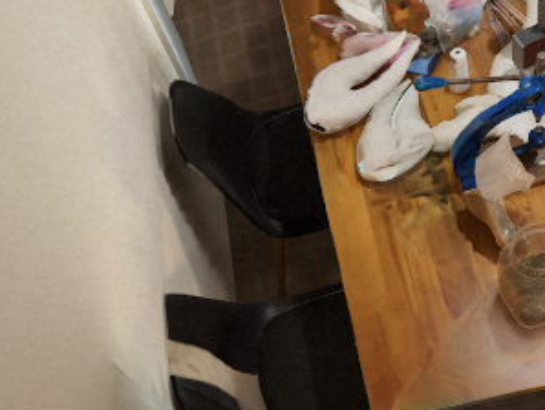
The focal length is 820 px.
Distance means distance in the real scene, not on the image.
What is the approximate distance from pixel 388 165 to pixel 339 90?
0.834 feet

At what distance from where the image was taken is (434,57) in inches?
83.89

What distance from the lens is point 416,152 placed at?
1.94m

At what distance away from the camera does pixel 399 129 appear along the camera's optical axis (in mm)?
1996

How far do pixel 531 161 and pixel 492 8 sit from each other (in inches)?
19.38

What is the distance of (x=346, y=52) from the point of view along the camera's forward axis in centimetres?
216.2

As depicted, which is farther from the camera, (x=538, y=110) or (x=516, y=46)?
(x=516, y=46)

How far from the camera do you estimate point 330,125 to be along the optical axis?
6.719 ft

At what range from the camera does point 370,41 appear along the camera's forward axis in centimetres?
214.7

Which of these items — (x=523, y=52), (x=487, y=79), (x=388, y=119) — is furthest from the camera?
(x=388, y=119)

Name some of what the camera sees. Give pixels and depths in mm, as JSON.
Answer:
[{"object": "blue eyelet press", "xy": [470, 134], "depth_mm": 1768}]

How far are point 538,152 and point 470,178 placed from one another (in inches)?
6.50

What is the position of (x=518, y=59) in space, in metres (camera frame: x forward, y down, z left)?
(1.923, -0.325, -0.558)

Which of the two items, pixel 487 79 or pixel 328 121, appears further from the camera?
pixel 328 121

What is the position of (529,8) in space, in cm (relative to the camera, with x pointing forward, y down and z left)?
(213.3, -48.6, -64.2)

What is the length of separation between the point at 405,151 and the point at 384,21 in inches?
16.46

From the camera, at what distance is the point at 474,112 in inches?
77.68

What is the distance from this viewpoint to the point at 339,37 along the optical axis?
220.8cm
